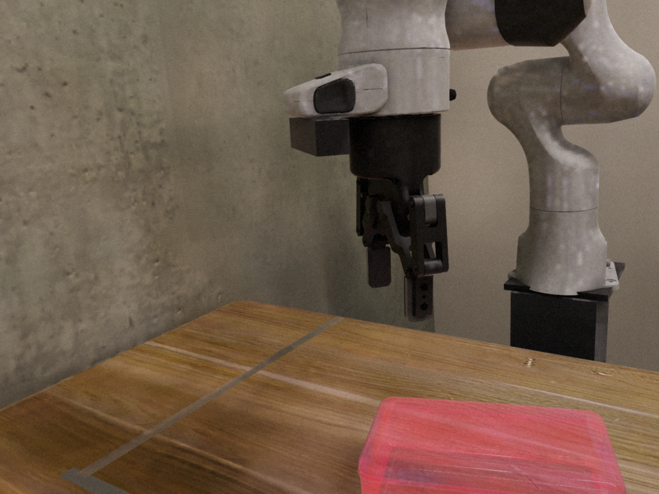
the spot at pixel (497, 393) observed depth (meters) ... 0.678
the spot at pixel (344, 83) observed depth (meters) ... 0.418
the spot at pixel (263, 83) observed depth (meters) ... 1.107
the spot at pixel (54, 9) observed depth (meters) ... 0.756
